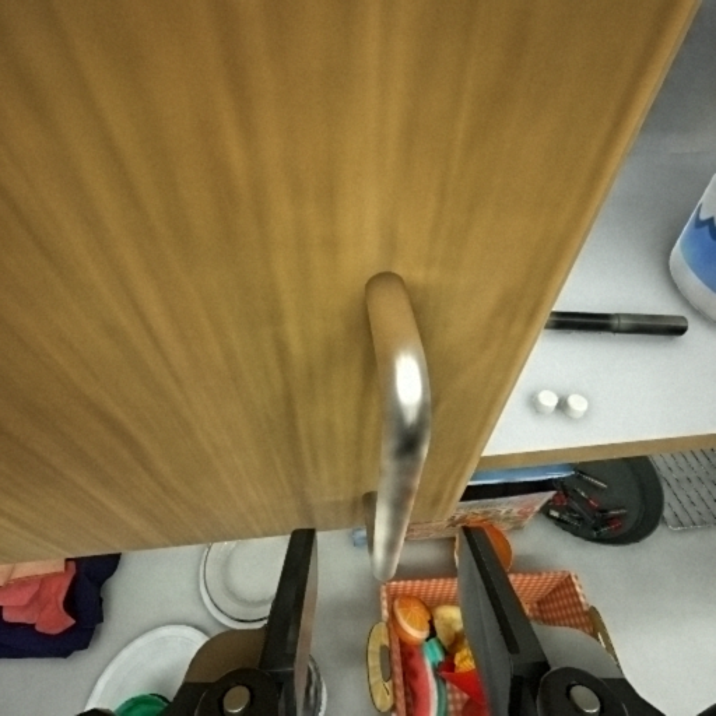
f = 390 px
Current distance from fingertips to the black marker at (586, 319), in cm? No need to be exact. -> 19
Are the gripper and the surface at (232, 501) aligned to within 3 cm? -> no
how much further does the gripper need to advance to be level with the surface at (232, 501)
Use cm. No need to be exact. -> 4
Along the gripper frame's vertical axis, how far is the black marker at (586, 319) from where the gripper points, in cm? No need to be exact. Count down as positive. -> -4
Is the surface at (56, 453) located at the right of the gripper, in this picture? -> no
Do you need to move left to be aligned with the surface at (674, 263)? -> no
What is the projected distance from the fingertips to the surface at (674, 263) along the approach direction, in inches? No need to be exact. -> 7
